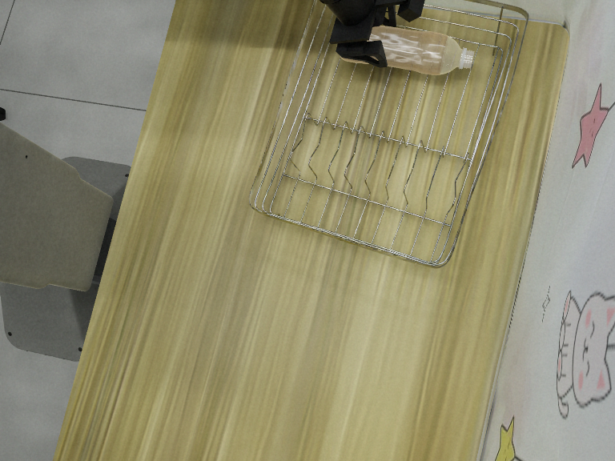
How far is the silver wire dish rack at (258,210) from me, looking through this camera? -> 0.832 metres
Quick one: depth of pixel (426,161)? -> 0.923 metres
is pixel (84,431) closer than 0.5 metres to the camera -> no
Depth estimate for pixel (361,436), please. -> 0.847 metres
What is the direct line distance between the silver wire dish rack at (258,210) and pixel (398,235)? -> 0.229 metres
Depth to pixel (15,339), please. -> 1.347 metres
